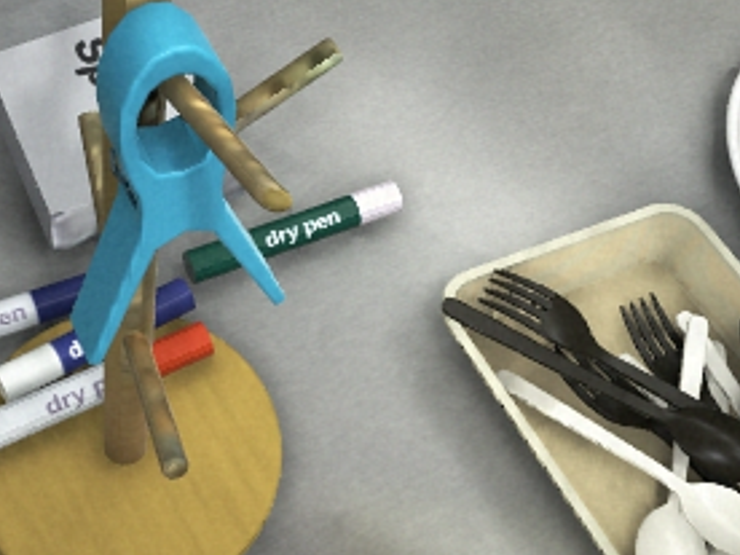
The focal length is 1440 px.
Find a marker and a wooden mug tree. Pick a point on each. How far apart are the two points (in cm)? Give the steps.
Marker: pixel (22, 368), depth ≈ 64.5 cm
Wooden mug tree: pixel (111, 500), depth ≈ 63.1 cm
Gap across the image ≈ 6.9 cm
Depth gap = 64.5 − 63.1 = 1.4 cm
Straight-line distance = √(gap across the image² + depth gap²) = √(6.9² + 1.4²) = 7.0 cm
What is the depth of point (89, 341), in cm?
45.4
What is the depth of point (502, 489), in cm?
67.1
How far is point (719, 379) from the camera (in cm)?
70.7
